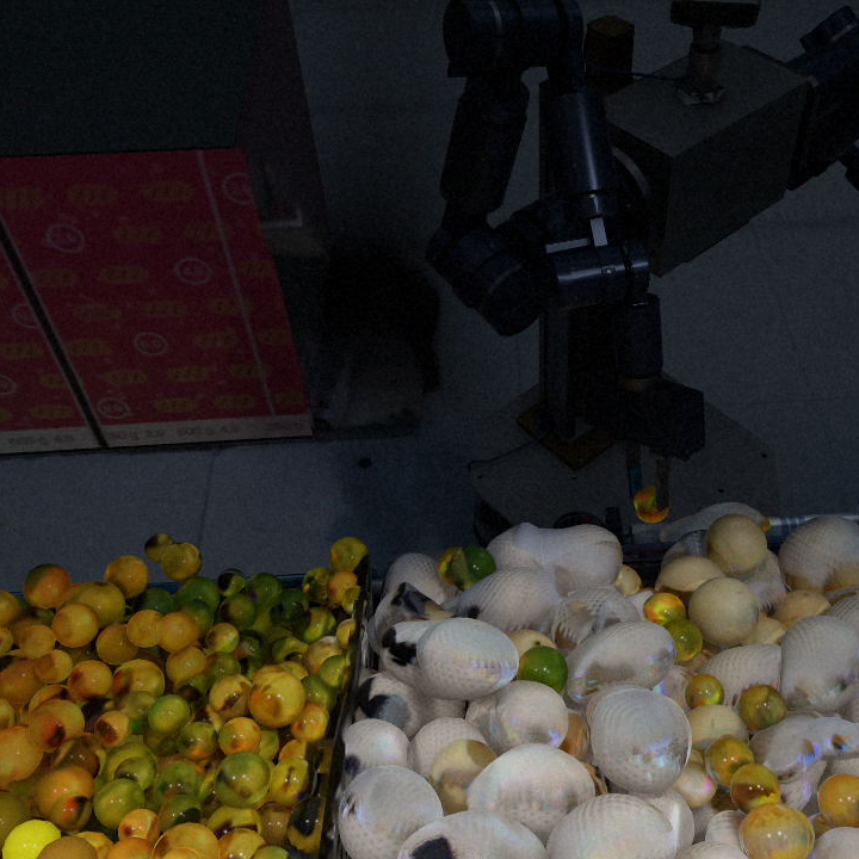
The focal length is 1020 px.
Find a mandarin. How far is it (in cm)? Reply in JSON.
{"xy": [284, 694], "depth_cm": 108.1}
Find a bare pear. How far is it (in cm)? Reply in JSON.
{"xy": [721, 610], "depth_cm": 119.5}
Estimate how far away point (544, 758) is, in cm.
96.3
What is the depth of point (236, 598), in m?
1.306
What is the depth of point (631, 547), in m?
1.454
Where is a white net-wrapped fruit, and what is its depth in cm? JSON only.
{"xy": [468, 668], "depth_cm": 100.8}
